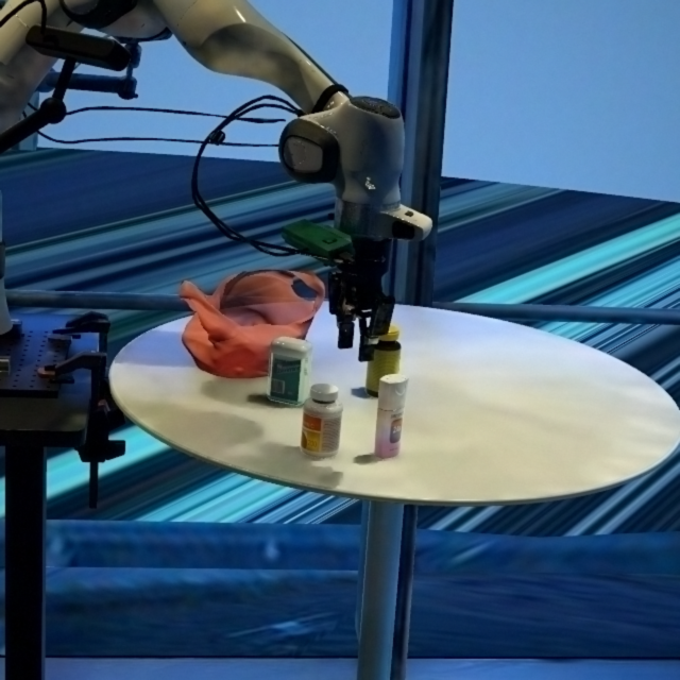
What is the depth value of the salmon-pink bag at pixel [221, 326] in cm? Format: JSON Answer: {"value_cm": 267}
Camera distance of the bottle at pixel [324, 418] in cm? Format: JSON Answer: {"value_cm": 240}
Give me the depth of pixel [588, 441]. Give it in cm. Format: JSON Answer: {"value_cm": 257}
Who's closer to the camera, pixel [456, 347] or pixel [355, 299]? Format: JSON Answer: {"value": "pixel [355, 299]"}
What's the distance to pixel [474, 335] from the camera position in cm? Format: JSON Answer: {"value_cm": 303}
